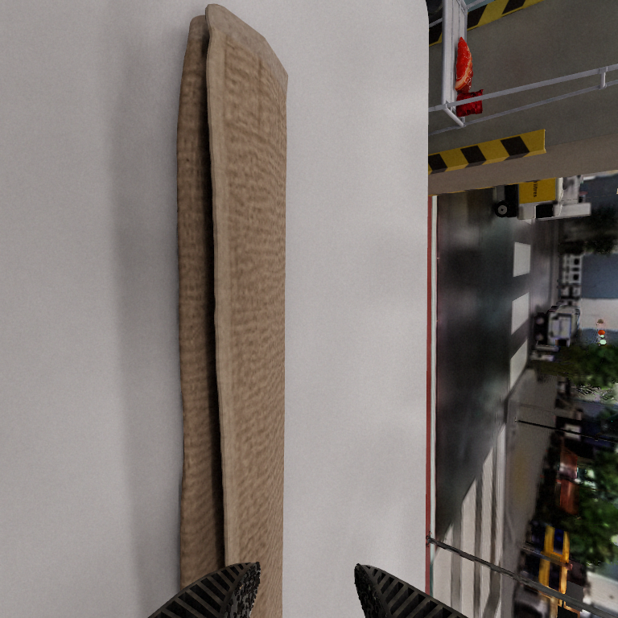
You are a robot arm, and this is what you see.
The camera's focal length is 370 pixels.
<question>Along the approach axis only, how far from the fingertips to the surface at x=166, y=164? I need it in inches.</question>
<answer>4.1</answer>
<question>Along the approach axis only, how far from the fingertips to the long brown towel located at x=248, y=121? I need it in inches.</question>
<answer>3.9</answer>
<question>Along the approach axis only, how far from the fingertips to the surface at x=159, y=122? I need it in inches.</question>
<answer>4.0</answer>
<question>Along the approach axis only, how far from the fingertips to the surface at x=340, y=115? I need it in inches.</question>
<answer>10.0</answer>
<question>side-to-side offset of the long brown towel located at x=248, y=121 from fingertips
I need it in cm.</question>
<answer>left: 3.5</answer>
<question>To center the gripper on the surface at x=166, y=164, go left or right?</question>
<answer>left</answer>
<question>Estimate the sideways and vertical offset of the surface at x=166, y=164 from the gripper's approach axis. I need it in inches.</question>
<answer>left: 3.4 / up: 6.6</answer>
